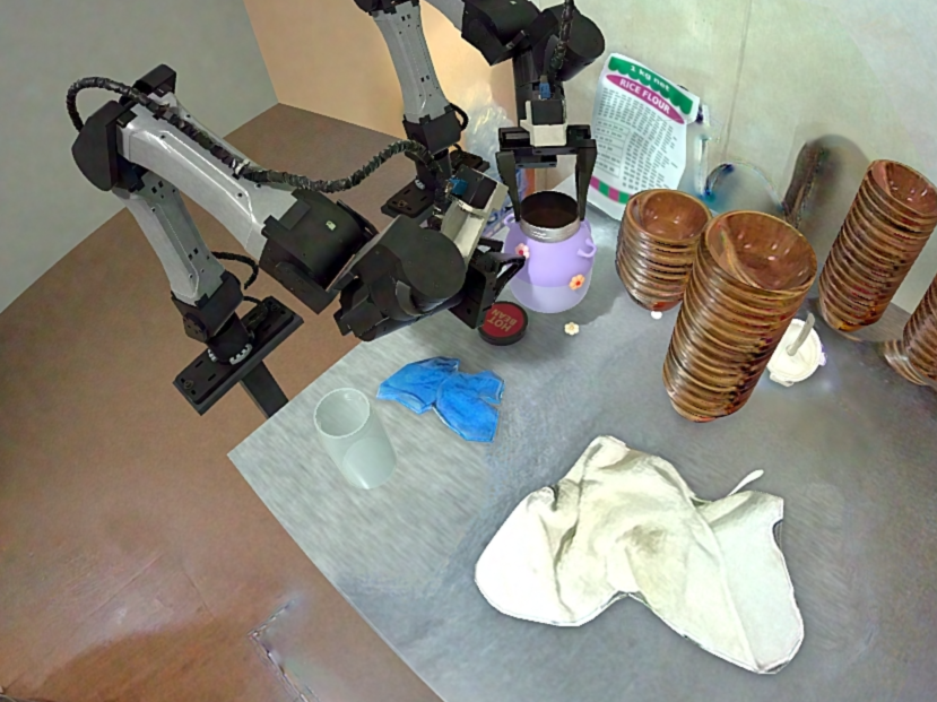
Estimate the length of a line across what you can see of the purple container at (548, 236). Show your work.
Real span ≈ 14.1 cm
Edge pixels: (542, 191), (559, 311)
Span in pixels = √((559 - 542)² + (311 - 191)²) = 121 px
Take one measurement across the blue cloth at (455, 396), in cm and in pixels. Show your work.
Real span ≈ 15.1 cm
Edge pixels: (391, 375), (499, 411)
Span in pixels = √((499 - 391)² + (411 - 375)²) = 114 px
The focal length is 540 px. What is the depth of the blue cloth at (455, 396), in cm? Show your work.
Distance from the camera = focal length × real span / span in pixels = 540 × 15.1 / 114 = 71.5 cm
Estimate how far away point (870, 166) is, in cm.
48.9
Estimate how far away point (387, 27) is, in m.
0.711
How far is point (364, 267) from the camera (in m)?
0.420
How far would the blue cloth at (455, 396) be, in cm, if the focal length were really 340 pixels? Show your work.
Distance from the camera = focal length × real span / span in pixels = 340 × 15.1 / 114 = 45.0 cm
